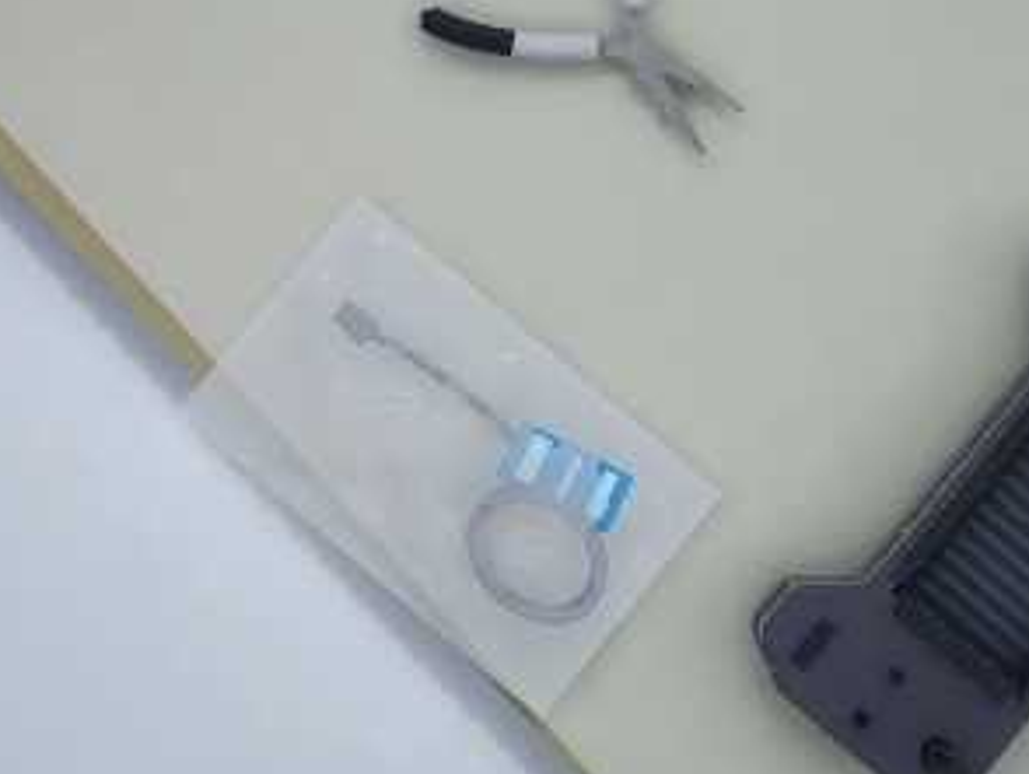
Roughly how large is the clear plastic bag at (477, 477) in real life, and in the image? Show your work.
Physical span ~ 18.4 cm
Endpoints: (266, 301), (630, 605)
Apparent span = sqrt((630 - 266)**2 + (605 - 301)**2) = 474 px
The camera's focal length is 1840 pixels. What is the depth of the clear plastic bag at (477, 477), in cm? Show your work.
Depth = focal length * physical span / apparent span = 1840 * 18.4 / 474 = 71.4 cm
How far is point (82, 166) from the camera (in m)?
0.725
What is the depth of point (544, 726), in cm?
70.8
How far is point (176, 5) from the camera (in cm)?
73.1
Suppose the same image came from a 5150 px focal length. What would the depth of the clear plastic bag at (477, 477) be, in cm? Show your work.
Depth = focal length * physical span / apparent span = 5150 * 18.4 / 474 = 199.9 cm
